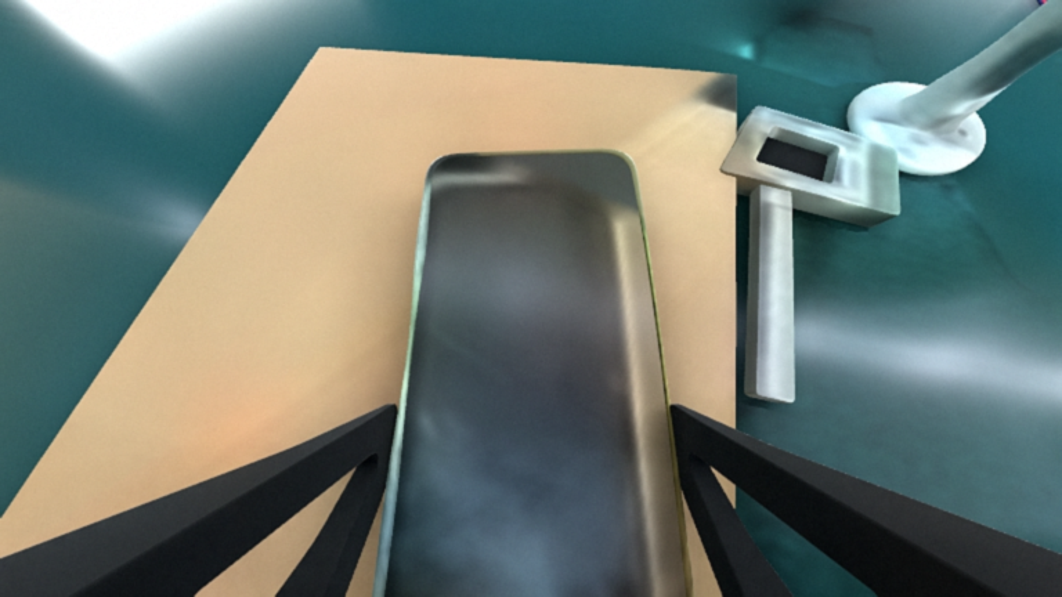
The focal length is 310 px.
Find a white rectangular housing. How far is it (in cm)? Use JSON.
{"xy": [848, 166], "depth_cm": 15.8}
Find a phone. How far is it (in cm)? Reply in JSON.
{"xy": [569, 337], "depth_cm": 10.5}
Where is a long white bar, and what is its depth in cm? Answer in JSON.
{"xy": [761, 372], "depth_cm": 12.9}
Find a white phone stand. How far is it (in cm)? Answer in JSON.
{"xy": [909, 120], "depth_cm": 16.7}
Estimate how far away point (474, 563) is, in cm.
8.4
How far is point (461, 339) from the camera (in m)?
0.104
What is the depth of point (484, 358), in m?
0.102
